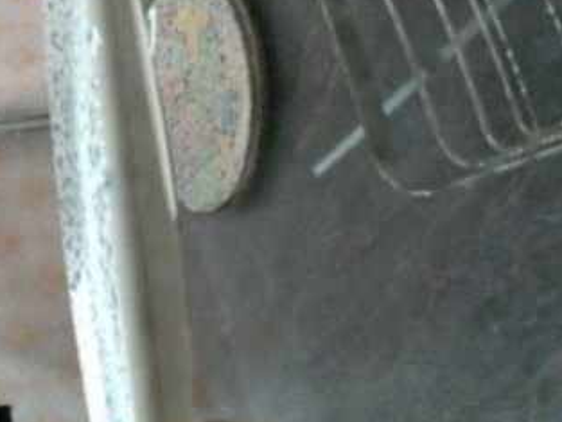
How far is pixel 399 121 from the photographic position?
352 mm

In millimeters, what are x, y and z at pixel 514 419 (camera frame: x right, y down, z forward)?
(148, 125, 301)

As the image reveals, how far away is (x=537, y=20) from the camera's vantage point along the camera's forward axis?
9.97 inches

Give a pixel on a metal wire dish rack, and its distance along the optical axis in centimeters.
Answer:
(379, 149), 21.7 centimeters

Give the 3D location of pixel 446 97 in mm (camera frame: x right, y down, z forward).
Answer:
(101, -67, 316)

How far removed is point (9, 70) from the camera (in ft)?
2.22

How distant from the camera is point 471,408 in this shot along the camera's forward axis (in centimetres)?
33.1

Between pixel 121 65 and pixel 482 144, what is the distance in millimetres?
290

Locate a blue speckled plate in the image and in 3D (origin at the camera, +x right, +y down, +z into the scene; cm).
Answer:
(142, 374), at (-1.1, 1.4, 4.3)

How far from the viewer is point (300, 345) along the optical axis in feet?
1.62

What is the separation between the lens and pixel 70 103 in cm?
22.7

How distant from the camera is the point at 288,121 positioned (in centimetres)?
45.6

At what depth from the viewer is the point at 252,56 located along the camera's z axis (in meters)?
0.46

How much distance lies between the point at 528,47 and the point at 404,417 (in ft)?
0.88
